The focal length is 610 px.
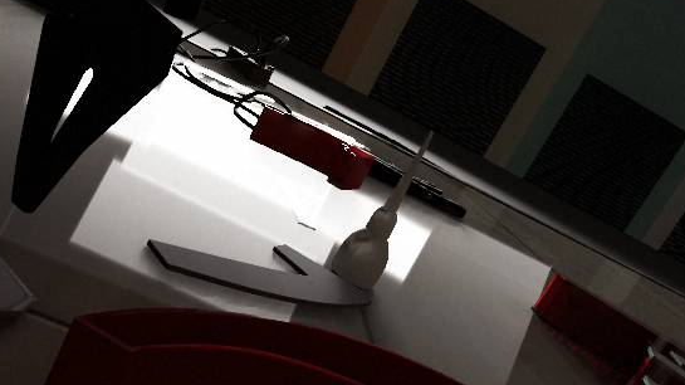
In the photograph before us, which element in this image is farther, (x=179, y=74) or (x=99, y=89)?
(x=179, y=74)

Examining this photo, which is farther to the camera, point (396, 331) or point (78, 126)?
point (396, 331)

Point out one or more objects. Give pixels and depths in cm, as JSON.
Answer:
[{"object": "red letter", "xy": [622, 327], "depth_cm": 53.2}, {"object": "black cord", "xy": [229, 98], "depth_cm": 81.2}, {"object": "translucent rounded bulb", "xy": [356, 261], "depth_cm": 38.9}]

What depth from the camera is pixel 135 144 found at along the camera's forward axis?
44.2cm

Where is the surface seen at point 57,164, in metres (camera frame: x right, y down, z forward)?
(-0.103, -0.010, 0.217)

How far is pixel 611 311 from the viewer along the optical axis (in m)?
0.537

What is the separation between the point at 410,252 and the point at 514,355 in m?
0.155

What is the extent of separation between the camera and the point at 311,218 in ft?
1.622

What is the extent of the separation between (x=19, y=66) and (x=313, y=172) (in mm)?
307

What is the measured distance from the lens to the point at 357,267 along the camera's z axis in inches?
15.31

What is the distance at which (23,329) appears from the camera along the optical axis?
19.4cm

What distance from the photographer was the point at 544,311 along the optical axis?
0.562 m

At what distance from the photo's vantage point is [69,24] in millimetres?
232

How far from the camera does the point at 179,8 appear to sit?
0.225 metres

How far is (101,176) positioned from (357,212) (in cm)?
29.8

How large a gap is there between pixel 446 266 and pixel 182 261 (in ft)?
1.115

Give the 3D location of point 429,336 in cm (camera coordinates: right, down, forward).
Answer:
(5.4, 9.0, 37.6)

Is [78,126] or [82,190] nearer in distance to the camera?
[78,126]
